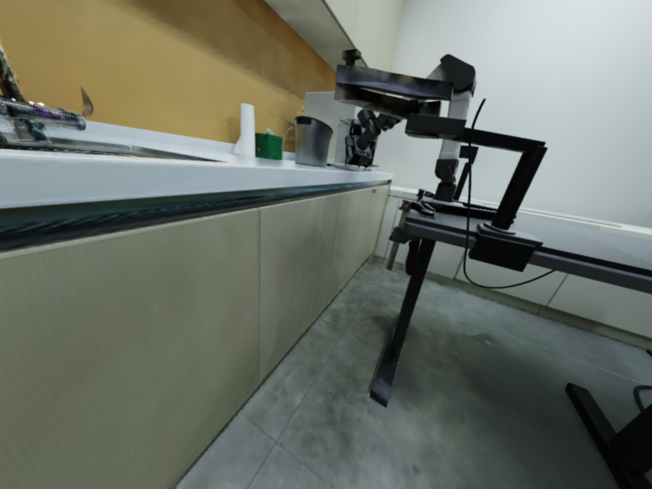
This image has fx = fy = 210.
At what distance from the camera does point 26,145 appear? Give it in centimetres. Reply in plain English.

Point 26,145 is at a depth of 41.1 centimetres.

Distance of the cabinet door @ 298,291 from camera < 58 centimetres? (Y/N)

N.

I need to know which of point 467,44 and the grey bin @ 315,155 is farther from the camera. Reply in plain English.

Measured from the camera, the farther of point 467,44 and the grey bin @ 315,155 is point 467,44.

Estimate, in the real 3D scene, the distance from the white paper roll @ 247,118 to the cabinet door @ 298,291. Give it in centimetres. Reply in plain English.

The cabinet door @ 298,291 lies at a distance from the white paper roll @ 247,118 of about 80.6 centimetres.

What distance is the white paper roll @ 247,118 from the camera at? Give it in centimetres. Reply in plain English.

Judging by eye, the white paper roll @ 247,118 is 93.3 centimetres from the camera.

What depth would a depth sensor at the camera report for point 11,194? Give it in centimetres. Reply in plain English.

The depth of point 11,194 is 18.6 centimetres.

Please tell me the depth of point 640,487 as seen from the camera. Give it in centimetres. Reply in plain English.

The camera sees point 640,487 at a depth of 65.5 centimetres.

